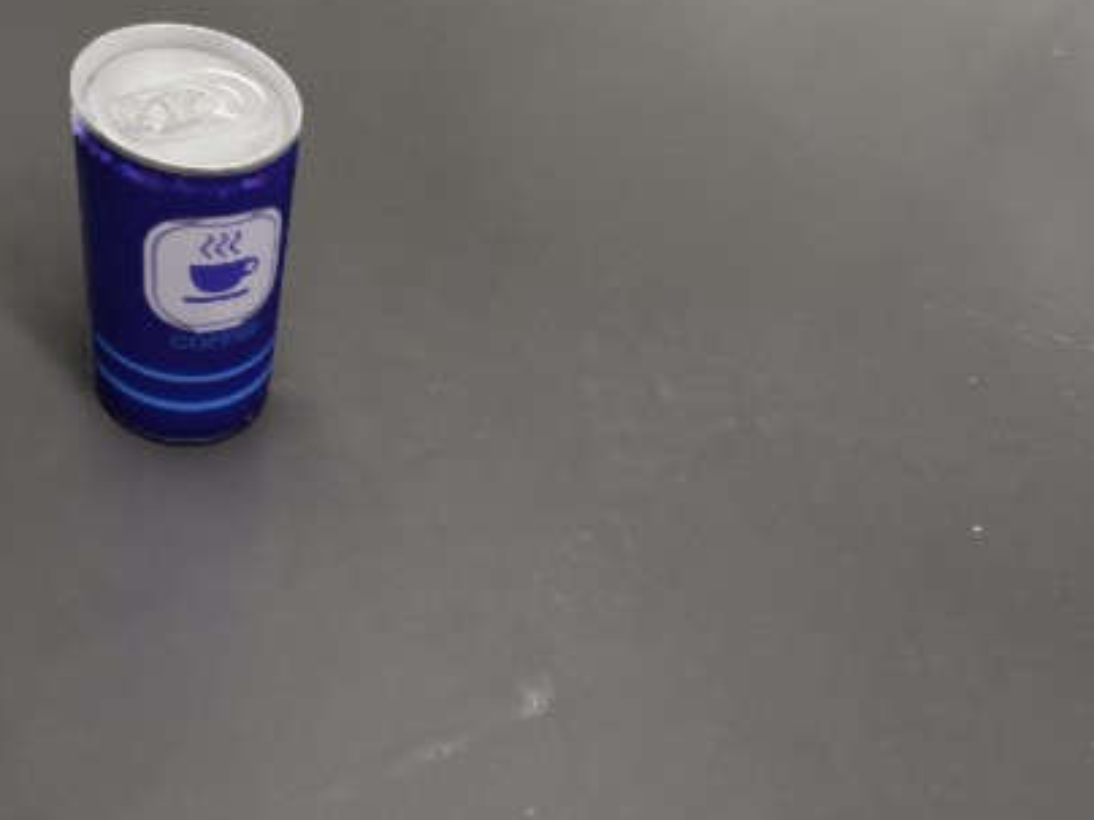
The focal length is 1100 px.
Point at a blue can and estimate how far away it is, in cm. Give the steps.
Location: (161, 312)
Edge pixels: (185, 25), (185, 446)
Apparent size = 446 - 25 = 421 px
True size: about 11.4 cm
Distance = focal length * true size / apparent size = 1100 * 11.4 / 421 = 29.8 cm
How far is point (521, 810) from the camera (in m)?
0.30
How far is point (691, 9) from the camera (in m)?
0.55
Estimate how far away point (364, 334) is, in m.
0.37
